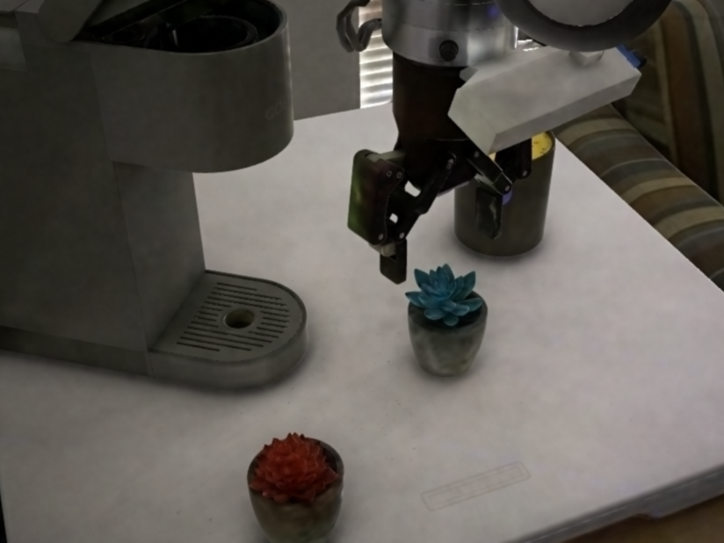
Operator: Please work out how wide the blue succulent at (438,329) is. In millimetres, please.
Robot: Around 60 millimeters.
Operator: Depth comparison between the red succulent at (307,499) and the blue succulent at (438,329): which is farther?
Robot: The blue succulent.
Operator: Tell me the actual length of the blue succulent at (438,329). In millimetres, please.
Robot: Around 88 millimeters.
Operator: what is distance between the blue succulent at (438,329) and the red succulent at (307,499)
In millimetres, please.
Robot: Around 188 millimeters.
